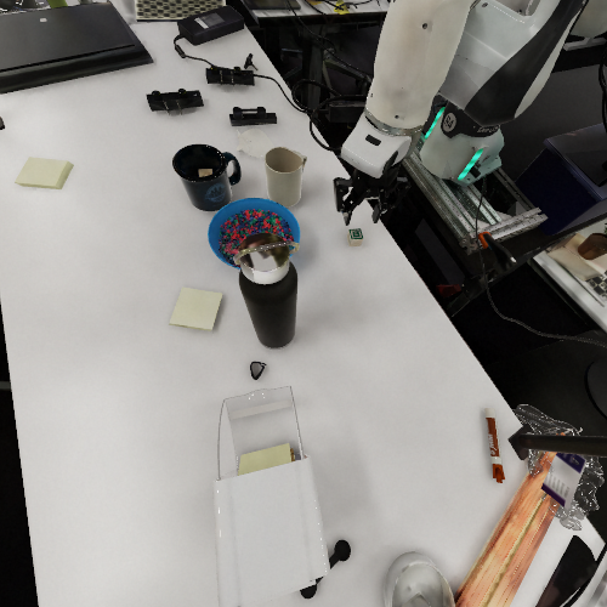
What's the distance from my viewpoint to the dark blue mug at <206, 196>?
24.5 in
camera to the plastic box at <271, 522> distance pls
12.2 in
Which of the black power adapter at <228, 23> or the spot at pixel <488, 549> is the shorter distance from the camera?
The spot at pixel <488, 549>
Between the plastic box at <271, 522> and the black power adapter at <228, 23>, how far is it?
51.9 in
